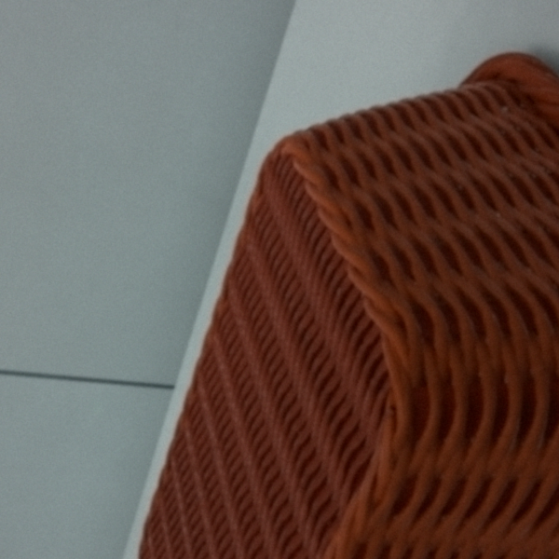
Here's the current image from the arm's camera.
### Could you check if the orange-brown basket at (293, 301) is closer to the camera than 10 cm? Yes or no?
no

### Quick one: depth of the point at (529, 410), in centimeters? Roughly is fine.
21 cm or so.

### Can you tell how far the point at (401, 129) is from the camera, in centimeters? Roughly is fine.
30 cm from the camera.

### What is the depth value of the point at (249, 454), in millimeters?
Close to 305 mm.

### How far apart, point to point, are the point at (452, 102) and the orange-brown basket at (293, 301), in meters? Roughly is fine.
approx 0.09 m

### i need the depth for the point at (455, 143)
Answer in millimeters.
Around 293 mm.

